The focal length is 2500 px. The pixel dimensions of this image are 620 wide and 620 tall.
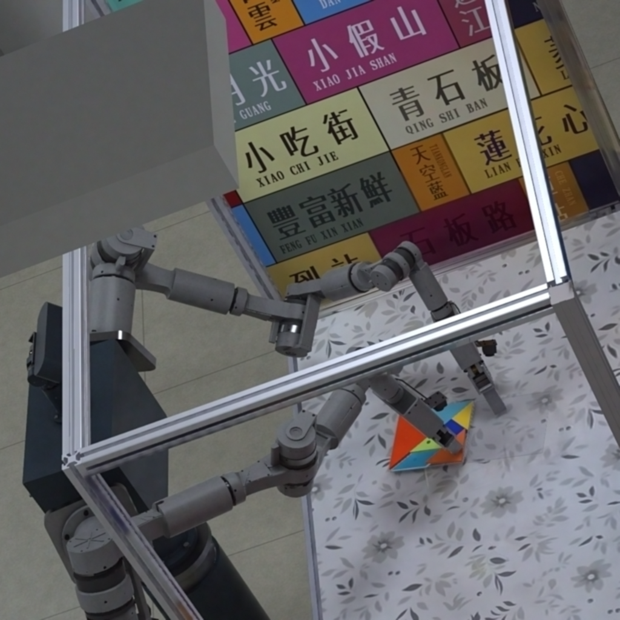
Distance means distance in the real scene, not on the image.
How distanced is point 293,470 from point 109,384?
0.39 m

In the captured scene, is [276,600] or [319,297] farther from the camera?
[276,600]

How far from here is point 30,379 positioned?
4.03 m

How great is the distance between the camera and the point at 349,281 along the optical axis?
4404 millimetres

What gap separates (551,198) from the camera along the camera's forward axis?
11.169ft

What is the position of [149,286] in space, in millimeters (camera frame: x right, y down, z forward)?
(-288, -42, 4485)

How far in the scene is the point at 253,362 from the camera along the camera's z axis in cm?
596.8

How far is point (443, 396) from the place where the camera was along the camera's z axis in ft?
14.21

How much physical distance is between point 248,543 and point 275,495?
13.6cm

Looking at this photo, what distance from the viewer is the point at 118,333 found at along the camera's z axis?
425.8 cm

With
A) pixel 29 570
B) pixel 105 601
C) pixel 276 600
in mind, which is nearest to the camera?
pixel 105 601

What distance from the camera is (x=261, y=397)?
3351 millimetres

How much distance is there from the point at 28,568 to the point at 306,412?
202.2 centimetres

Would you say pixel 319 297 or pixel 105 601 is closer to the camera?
pixel 105 601

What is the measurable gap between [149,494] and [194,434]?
762 mm

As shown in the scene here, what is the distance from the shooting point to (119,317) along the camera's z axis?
4.33m

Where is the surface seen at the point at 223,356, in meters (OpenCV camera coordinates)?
(-0.208, 0.112, 6.028)
